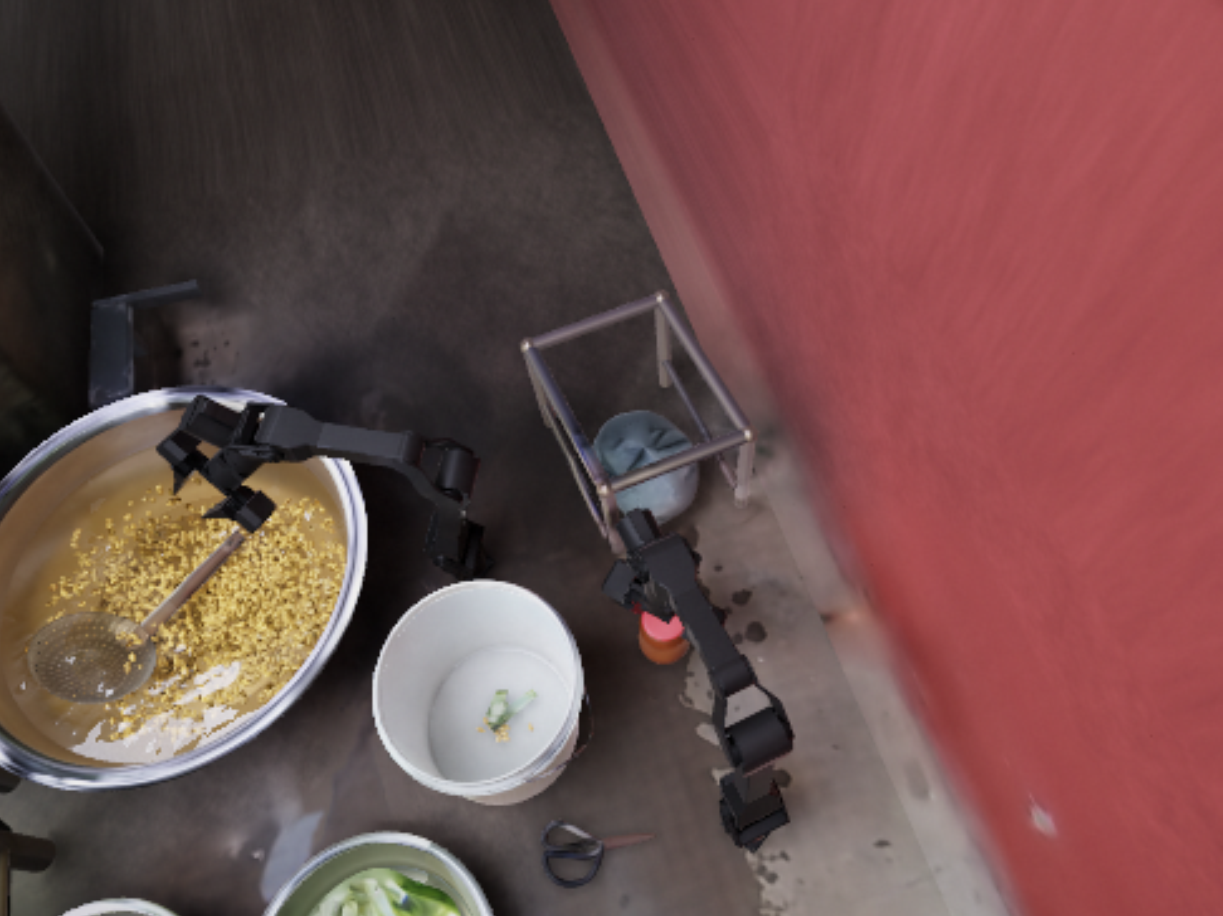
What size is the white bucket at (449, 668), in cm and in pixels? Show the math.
Physical size ≈ 33.9 cm
Opposite edges: (454, 583), (502, 804)
Size in pixels = √((502 - 454)² + (804 - 583)²) = 226 px
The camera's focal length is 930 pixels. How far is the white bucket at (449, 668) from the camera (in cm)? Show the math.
Distance from the camera = focal length × physical size / size in pixels = 930 × 33.9 / 226 = 139.5 cm
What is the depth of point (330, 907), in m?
1.34
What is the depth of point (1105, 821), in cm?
106.6
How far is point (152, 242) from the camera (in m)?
2.07
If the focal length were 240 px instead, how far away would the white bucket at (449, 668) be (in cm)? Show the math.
Distance from the camera = focal length × physical size / size in pixels = 240 × 33.9 / 226 = 36.0 cm
